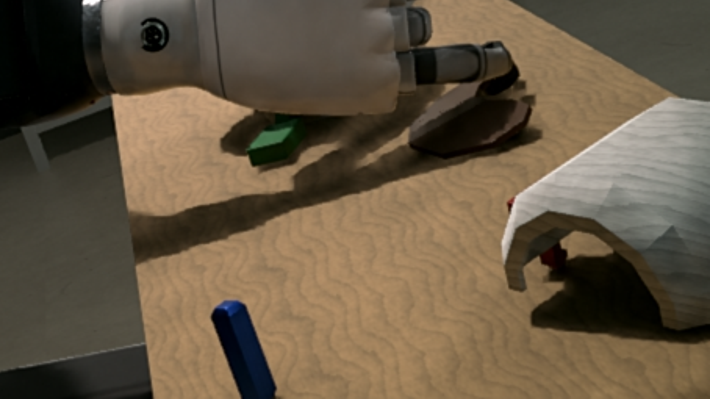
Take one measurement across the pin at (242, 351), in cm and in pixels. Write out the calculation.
Actual size: about 1.3 cm
Edge pixels: (225, 358), (261, 344)
Size in pixels = sqrt((261 - 225)^2 + (358 - 344)^2) = 39 px
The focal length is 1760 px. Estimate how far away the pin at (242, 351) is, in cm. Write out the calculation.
Depth = focal length * actual size / size in pixels = 1760 * 1.3 / 39 = 58.7 cm
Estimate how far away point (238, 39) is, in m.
0.763
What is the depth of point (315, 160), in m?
0.830
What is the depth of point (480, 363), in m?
0.545
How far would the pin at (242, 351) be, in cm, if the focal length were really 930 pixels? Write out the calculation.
Depth = focal length * actual size / size in pixels = 930 * 1.3 / 39 = 31.0 cm
